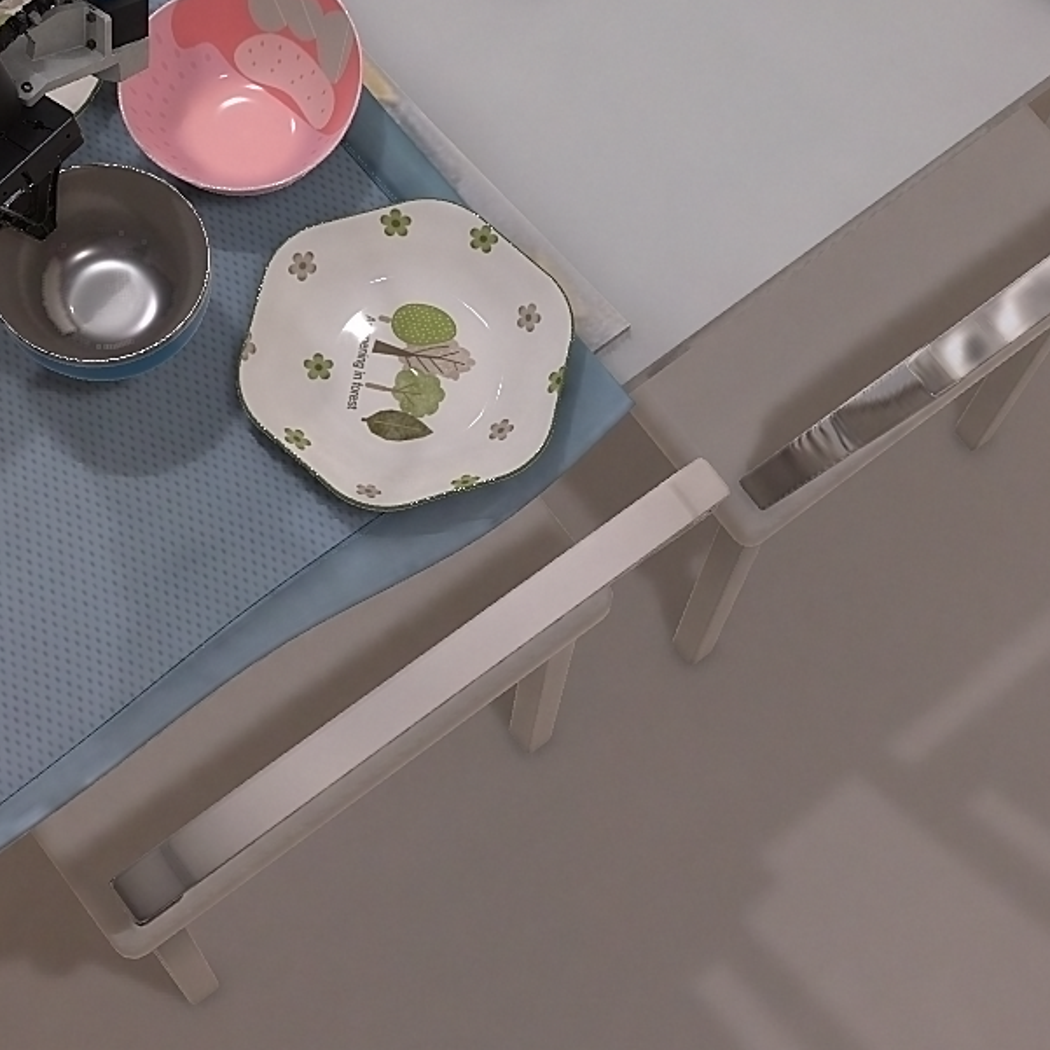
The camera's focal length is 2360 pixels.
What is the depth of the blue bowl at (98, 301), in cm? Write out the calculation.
Actual size ≈ 12.2 cm
Edge pixels: (14, 341), (191, 206)
Apparent size = √((191 - 14)² + (341 - 206)²) = 223 px
Distance = focal length · actual size / apparent size = 2360 · 12.2 / 223 = 129.1 cm
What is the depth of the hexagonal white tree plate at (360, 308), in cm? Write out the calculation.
Actual size ≈ 19.8 cm
Edge pixels: (279, 244), (532, 461)
Apparent size = √((532 - 279)² + (461 - 244)²) = 333 px
Distance = focal length · actual size / apparent size = 2360 · 19.8 / 333 = 140.3 cm
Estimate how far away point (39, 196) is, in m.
1.29
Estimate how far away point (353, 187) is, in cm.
143.6
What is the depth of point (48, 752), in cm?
128.6
